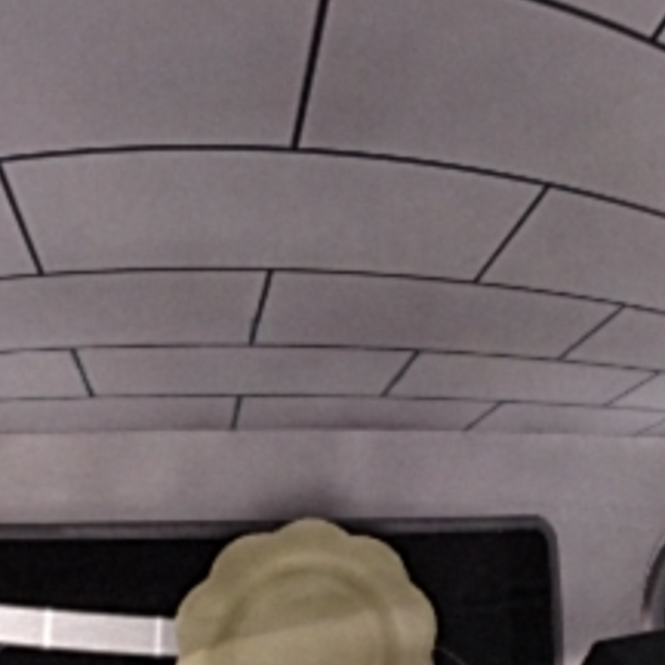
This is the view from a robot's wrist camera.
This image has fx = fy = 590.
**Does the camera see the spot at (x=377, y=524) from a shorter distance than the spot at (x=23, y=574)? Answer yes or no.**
No.

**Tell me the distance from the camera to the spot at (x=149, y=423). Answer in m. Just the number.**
0.212

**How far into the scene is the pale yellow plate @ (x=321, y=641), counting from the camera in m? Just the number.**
0.191

